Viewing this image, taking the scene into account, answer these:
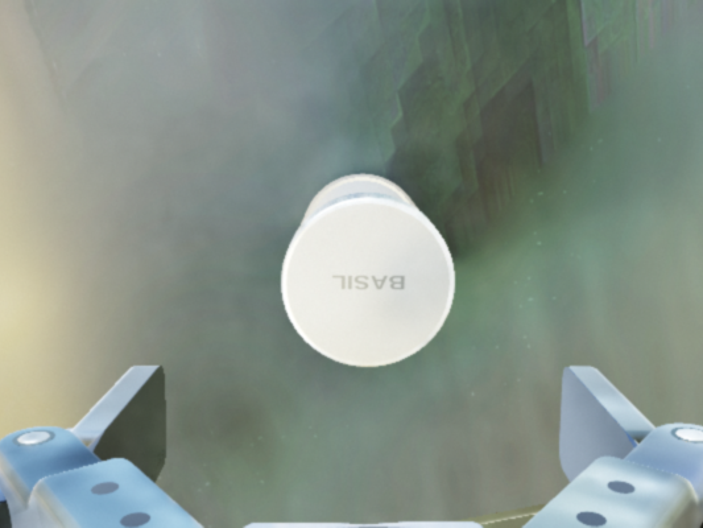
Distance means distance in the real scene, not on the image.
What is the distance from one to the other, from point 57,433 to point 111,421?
0.46 inches

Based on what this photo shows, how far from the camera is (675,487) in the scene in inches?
3.36

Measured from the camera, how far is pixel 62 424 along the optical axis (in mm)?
295

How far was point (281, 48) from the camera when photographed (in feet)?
0.879

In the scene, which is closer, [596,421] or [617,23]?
[596,421]

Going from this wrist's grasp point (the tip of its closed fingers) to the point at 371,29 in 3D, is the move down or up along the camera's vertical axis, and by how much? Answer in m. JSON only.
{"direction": "up", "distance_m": 0.113}

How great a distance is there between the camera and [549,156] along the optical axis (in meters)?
0.276

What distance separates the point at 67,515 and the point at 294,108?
0.686 ft

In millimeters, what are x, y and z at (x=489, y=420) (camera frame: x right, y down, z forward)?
(55, 62, 296)

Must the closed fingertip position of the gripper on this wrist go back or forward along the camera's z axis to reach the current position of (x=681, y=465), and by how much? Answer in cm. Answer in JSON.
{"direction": "back", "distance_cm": 6.8}

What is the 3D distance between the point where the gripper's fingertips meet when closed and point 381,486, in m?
0.147

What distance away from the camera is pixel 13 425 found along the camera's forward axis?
0.295 meters

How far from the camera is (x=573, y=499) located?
0.270 feet

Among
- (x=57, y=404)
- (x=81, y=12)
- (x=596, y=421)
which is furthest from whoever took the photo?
(x=57, y=404)

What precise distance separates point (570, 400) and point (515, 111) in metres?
0.151

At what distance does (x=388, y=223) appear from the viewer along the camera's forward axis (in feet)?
0.616

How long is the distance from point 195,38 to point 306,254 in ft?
0.389

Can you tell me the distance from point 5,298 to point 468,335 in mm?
177

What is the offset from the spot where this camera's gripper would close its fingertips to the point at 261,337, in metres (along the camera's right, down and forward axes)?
(-0.037, -0.001, 0.122)

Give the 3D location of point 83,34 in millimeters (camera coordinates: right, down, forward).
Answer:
(-95, -81, 267)

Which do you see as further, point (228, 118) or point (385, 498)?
point (385, 498)

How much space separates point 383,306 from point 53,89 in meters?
0.158

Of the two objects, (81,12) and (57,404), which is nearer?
(81,12)

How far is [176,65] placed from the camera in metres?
0.269

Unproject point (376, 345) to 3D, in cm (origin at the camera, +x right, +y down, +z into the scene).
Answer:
(0.7, 2.1, 19.4)

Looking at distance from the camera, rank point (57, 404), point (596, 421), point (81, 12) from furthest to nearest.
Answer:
point (57, 404) → point (81, 12) → point (596, 421)

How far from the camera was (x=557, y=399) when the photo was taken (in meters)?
0.294
